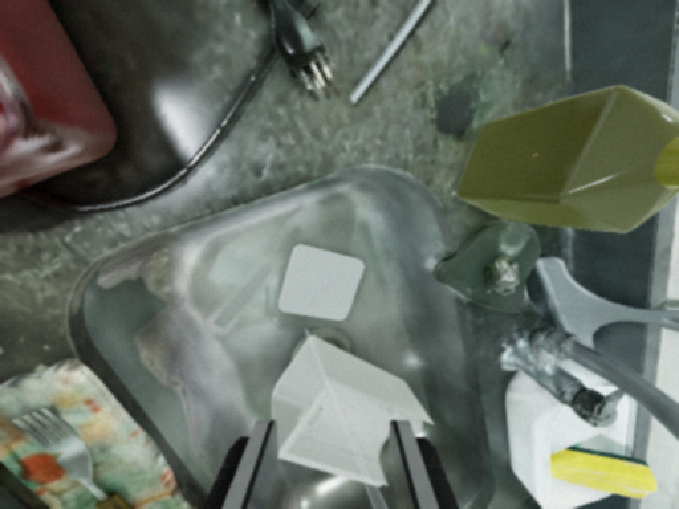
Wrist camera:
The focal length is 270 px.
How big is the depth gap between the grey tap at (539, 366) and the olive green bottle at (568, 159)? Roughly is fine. around 4 in
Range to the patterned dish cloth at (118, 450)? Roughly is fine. around 8 in
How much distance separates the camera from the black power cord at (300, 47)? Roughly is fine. around 6 in
